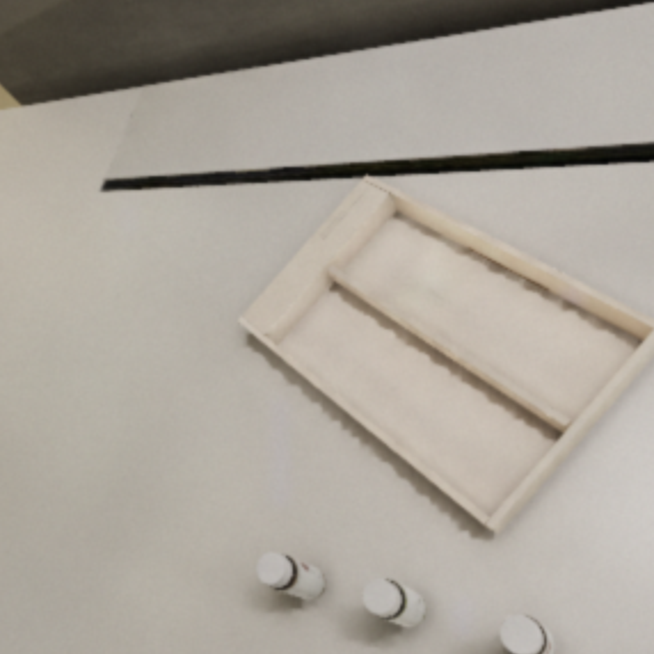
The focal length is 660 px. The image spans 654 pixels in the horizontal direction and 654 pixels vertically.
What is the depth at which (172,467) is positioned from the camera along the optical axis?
23.35 inches

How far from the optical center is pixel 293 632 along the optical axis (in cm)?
49.1

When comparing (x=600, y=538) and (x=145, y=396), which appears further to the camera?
(x=145, y=396)

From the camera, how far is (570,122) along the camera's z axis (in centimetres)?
61.1

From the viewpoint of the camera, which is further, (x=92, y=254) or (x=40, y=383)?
(x=92, y=254)

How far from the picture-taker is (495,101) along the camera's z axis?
0.652 m

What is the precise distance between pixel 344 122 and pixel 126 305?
0.306m

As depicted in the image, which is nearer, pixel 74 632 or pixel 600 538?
pixel 600 538

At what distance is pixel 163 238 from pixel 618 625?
0.556m

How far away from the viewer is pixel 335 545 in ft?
1.676

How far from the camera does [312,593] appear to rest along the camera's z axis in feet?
1.571

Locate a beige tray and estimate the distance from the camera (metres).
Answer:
(465, 323), 0.557 metres

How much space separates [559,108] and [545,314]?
0.205 meters

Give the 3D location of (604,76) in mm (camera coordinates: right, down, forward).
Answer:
(235, -217, 621)

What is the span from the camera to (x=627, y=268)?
0.535 meters

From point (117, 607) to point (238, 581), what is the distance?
0.120m

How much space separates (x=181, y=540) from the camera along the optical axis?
1.825ft

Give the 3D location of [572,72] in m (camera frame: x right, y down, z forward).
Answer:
(0.213, -0.228, 0.635)
